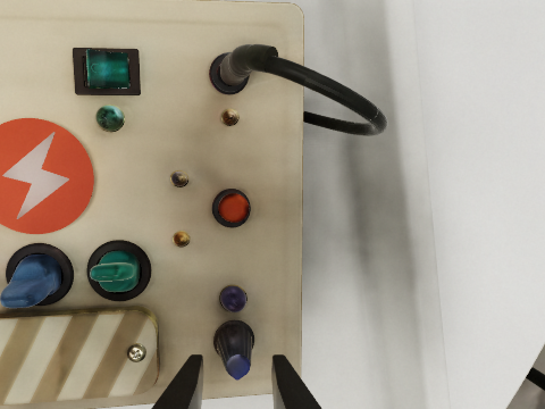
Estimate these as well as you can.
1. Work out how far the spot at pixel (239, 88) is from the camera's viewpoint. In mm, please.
122 mm
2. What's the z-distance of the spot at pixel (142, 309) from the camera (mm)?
124 mm
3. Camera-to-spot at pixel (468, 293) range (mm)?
198 mm
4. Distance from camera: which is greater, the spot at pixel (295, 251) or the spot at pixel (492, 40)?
the spot at pixel (492, 40)
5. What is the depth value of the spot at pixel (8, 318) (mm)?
113 mm
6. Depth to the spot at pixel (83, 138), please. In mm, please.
115 mm
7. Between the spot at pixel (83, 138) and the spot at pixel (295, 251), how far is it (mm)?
88 mm
